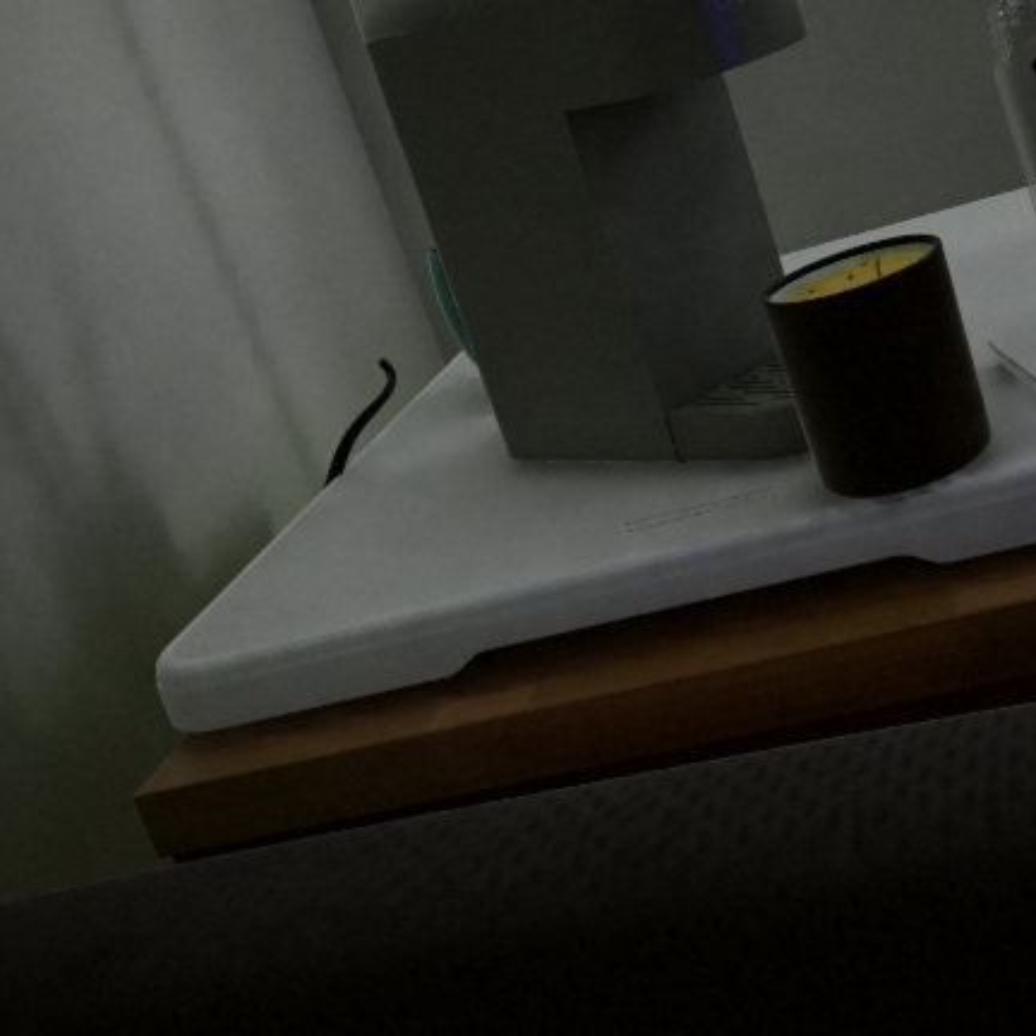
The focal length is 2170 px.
the dark brown tapered cup near x=854, y=396 camera distance (centimetres)	98.3
width (the dark brown tapered cup near x=854, y=396) (centimetres)	8.5
the coffee maker drip tray near x=771, y=423 depth (centimetres)	110.1
